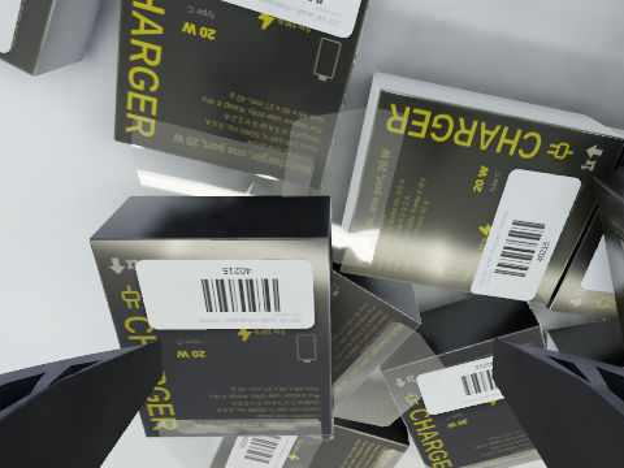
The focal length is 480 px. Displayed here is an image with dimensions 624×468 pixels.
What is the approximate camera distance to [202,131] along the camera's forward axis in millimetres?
170

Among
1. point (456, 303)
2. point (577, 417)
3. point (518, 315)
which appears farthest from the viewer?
point (456, 303)

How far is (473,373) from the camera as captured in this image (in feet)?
0.709

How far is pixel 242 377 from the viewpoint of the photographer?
17.8 cm

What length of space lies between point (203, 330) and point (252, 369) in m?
0.024

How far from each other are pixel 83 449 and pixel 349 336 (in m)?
0.126

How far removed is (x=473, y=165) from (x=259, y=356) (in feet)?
0.337

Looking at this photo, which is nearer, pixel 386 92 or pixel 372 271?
pixel 386 92

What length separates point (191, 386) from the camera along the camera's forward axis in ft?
0.595

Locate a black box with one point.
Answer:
[421, 222]

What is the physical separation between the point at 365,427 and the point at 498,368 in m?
0.139

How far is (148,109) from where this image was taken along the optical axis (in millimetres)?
167

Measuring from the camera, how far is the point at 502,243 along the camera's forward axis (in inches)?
7.22

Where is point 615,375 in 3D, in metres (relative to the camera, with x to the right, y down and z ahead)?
(0.061, 0.028, 0.091)

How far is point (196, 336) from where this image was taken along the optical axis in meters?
0.170

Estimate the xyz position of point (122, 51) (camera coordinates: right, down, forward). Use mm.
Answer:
(-60, -58, 159)

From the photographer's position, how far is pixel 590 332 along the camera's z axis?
0.766ft

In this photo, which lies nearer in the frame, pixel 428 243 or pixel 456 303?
pixel 428 243
